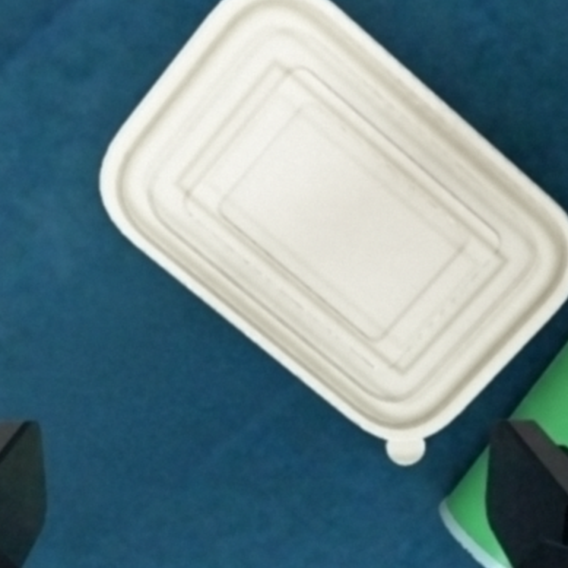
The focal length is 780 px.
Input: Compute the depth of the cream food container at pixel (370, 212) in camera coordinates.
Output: Close to 32.6 cm.
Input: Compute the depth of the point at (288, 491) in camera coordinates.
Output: Close to 39.5 cm.
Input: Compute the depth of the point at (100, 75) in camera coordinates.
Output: Close to 35.6 cm.
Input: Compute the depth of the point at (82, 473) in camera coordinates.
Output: Close to 39.2 cm.
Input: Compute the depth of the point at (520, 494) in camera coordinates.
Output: Close to 13.0 cm.
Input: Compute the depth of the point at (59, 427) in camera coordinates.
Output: Close to 38.8 cm.
